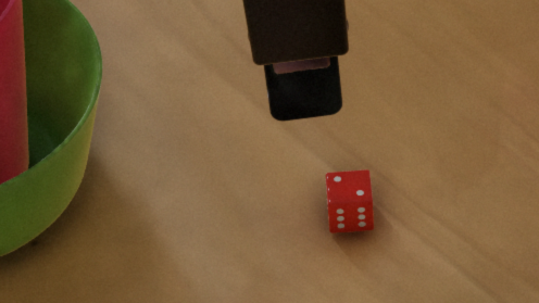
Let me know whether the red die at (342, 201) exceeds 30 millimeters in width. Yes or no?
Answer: No.
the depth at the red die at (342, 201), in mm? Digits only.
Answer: 729
